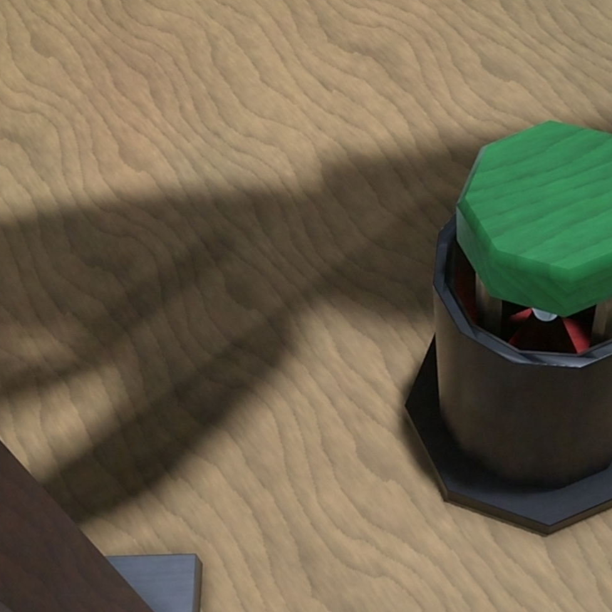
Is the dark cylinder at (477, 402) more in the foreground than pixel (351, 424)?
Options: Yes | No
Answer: Yes
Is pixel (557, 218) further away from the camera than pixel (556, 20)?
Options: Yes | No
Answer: No
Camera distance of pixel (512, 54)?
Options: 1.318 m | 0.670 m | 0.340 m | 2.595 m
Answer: 0.340 m
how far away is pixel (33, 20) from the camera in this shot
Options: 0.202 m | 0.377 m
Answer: 0.377 m
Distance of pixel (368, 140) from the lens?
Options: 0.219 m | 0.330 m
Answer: 0.330 m
